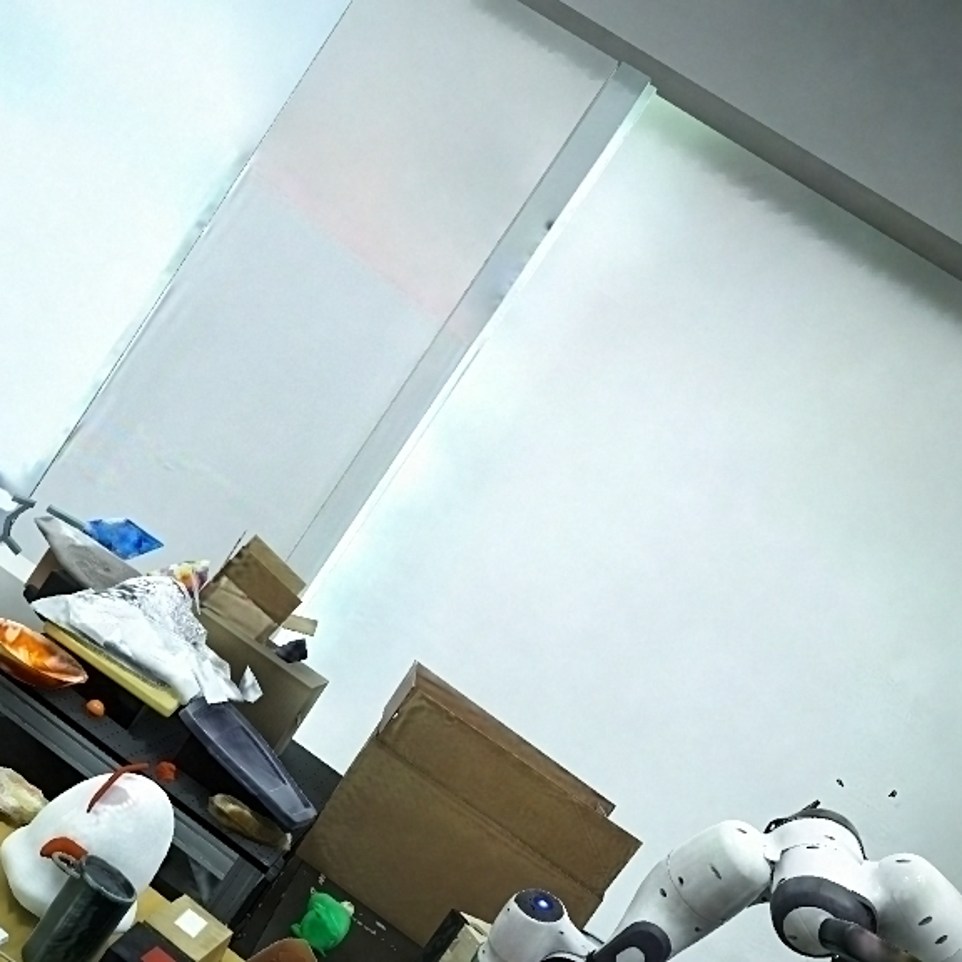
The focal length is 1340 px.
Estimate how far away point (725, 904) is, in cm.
170.8
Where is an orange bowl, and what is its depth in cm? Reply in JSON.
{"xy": [30, 648], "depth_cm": 231.5}
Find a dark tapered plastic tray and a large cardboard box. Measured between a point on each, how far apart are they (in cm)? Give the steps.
Dark tapered plastic tray: pixel (217, 730), depth ~ 233.9 cm
Large cardboard box: pixel (465, 775), depth ~ 247.9 cm
Gap in the image plane ~ 46.2 cm
Depth gap = 247.9 - 233.9 = 14.0 cm
Distance = sqrt(gap in the image plane**2 + depth gap**2) = sqrt(46.2**2 + 14.0**2) = 48.3 cm
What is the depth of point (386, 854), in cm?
250.8
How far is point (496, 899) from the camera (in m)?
2.472
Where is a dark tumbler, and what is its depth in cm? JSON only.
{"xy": [70, 929], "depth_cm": 151.6}
